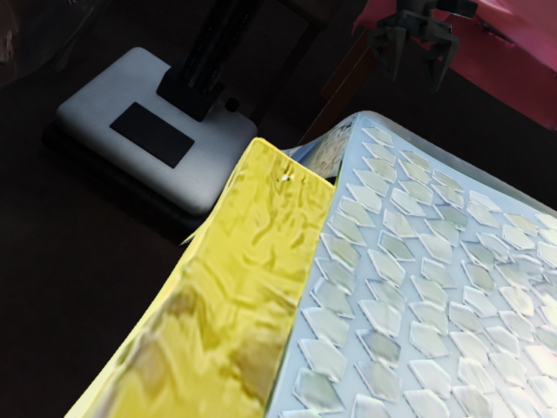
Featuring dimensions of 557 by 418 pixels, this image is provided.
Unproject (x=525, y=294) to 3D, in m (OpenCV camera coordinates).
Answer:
(0.342, 0.119, 0.901)

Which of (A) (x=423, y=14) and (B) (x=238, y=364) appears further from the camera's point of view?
(A) (x=423, y=14)

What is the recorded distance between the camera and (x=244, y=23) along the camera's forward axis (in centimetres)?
170.5

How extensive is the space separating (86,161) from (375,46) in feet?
3.249

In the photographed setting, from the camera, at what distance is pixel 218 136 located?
6.243 feet

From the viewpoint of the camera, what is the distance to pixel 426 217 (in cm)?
92.1

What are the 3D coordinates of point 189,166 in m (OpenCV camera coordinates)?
(-0.240, -0.114, 1.749)

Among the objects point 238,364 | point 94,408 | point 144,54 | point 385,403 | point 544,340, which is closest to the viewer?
point 94,408

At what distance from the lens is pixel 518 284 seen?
2.982 feet

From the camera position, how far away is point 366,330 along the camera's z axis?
70.7cm

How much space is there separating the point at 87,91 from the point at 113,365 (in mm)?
1331

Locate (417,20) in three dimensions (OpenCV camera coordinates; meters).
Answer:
(0.209, -0.283, 0.978)

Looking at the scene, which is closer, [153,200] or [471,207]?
[471,207]

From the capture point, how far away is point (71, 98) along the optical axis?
170.2 cm

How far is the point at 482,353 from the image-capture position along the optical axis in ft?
2.564

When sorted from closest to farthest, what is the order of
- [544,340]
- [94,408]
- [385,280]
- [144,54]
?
[94,408] → [385,280] → [544,340] → [144,54]

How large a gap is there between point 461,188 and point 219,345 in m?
0.549

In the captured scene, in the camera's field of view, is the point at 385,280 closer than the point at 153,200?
Yes

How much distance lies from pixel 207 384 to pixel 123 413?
9.4cm

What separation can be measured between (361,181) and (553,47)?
1.010 metres

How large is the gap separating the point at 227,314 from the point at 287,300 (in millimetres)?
76

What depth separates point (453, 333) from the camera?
0.779 m

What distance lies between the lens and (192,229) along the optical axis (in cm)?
175.3
